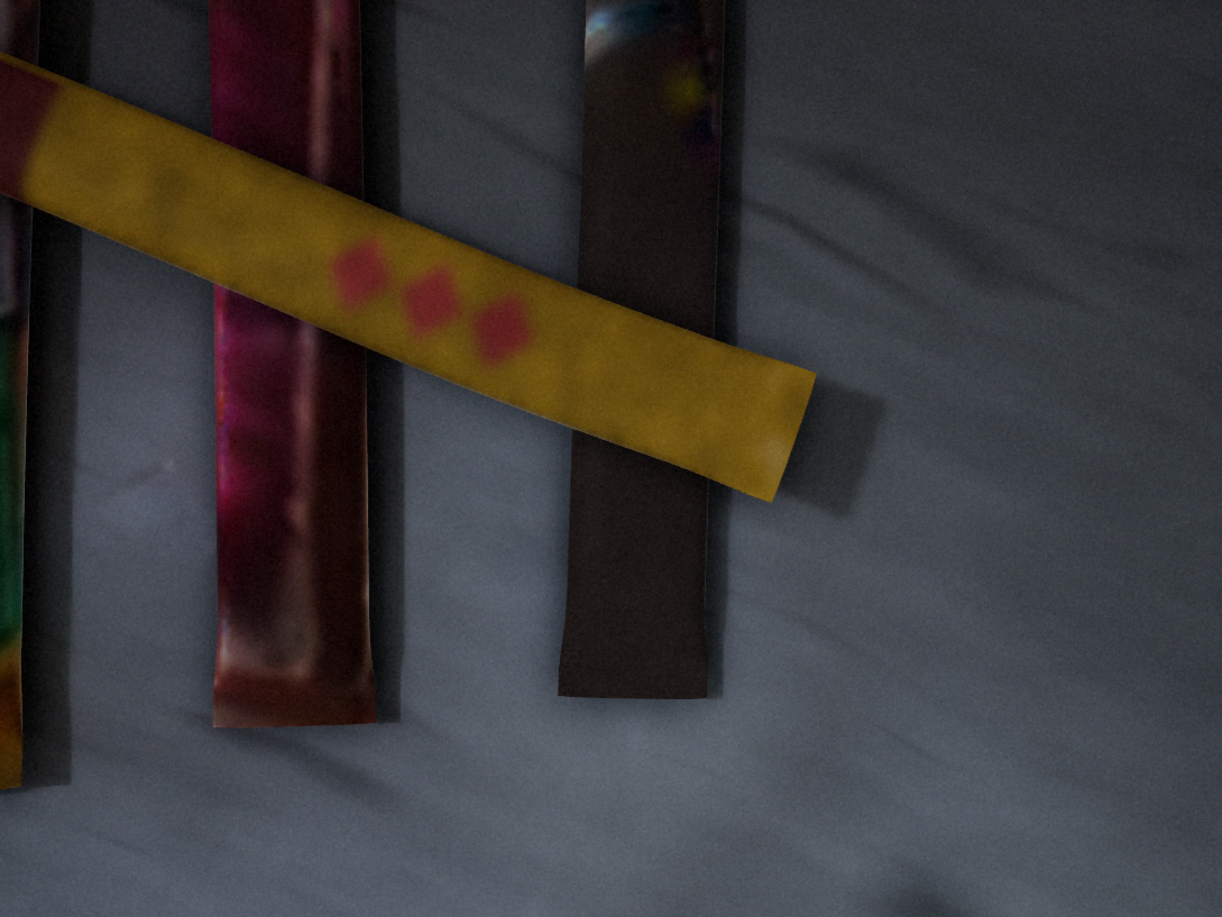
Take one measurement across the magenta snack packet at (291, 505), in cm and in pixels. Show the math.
Physical size ≈ 2.1 cm
Edges: (216, 505), (367, 505)
Size in pixels = 367 - 216 = 151 px
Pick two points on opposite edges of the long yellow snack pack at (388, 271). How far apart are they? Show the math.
Physical size ≈ 1.8 cm
Edges: (359, 344), (408, 221)
Size in pixels = sqrt((408 - 359)^2 + (344 - 221)^2) = 132 px
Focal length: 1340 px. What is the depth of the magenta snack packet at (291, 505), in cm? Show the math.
Distance = focal length * physical size / size in pixels = 1340 * 2.1 / 151 = 18.6 cm
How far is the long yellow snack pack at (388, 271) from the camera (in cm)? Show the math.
Distance = focal length * physical size / size in pixels = 1340 * 1.8 / 132 = 18.3 cm
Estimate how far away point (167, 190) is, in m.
0.177
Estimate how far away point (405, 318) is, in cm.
17.7
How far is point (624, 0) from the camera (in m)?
0.194
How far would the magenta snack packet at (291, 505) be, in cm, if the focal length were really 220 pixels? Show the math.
Distance = focal length * physical size / size in pixels = 220 * 2.1 / 151 = 3.1 cm
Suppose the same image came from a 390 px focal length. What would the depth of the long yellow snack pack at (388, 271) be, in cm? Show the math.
Distance = focal length * physical size / size in pixels = 390 * 1.8 / 132 = 5.3 cm
